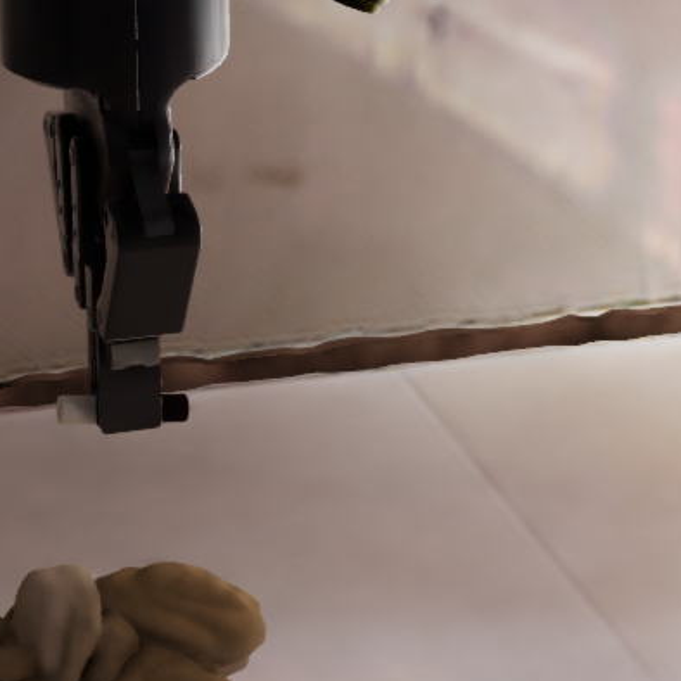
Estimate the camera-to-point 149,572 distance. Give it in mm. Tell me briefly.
It's about 842 millimetres away.
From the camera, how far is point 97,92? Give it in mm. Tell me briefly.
Around 917 millimetres.
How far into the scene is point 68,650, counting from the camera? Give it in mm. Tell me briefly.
Maybe 820 millimetres.
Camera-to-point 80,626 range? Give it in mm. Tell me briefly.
823 millimetres.
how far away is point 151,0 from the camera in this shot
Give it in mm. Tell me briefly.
I'd say 909 millimetres.
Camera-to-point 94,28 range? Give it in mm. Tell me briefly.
909 millimetres.
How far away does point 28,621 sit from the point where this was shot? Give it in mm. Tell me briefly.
Roughly 822 millimetres.
